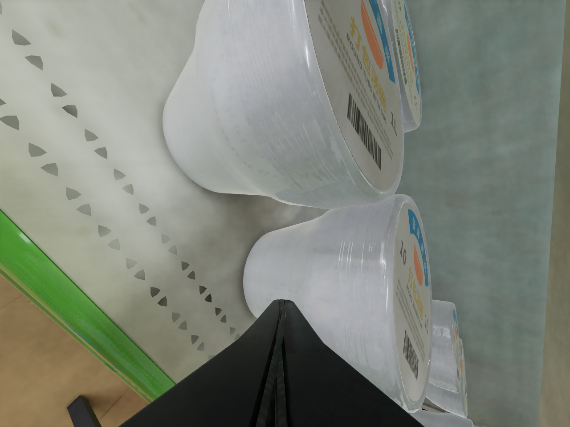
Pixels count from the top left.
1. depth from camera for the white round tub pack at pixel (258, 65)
75 millimeters
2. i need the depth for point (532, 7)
240 millimeters
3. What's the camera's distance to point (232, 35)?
78 millimeters
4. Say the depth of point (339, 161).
83 millimeters
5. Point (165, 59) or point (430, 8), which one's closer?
point (165, 59)
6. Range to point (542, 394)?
464 millimeters
